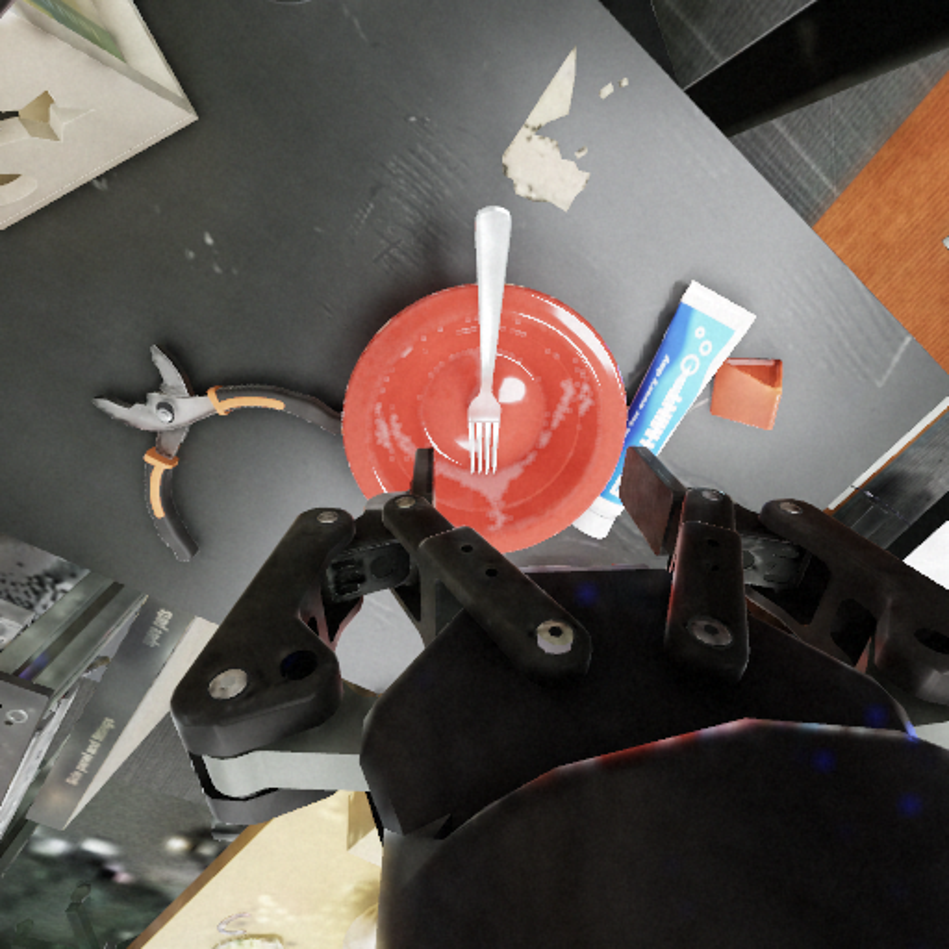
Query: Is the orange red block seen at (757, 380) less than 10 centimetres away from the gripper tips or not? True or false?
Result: false
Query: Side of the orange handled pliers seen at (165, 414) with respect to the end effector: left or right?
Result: I'm going with left.
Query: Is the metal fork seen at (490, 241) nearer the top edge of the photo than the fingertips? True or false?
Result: True.
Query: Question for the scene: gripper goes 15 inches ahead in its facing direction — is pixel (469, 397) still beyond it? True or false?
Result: false
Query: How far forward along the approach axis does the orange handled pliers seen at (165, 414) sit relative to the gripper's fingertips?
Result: It's 6.1 inches.
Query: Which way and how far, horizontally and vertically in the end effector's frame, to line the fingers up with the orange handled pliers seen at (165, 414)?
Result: Move the gripper 8.5 inches to the left and 1.2 inches down.
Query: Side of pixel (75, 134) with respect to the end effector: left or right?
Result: Left for pixel (75, 134).
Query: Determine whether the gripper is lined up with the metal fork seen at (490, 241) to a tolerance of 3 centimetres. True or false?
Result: false
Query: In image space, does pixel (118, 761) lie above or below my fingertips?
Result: In the image, pixel (118, 761) is below the fingertips.
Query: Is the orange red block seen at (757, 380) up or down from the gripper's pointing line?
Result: To aim directly at the orange red block seen at (757, 380), the end effector must shift, in its own frame, down.
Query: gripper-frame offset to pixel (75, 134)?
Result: The TCP reaches pixel (75, 134) after a tool-frame translation of 7.9 inches to the left, 4.6 inches up and 5.0 inches forward.
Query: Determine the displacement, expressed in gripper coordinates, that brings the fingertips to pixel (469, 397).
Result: Using the gripper's own axes, the move from the fingertips to pixel (469, 397) is 0.5 inches to the left, 1.1 inches down and 6.6 inches forward.
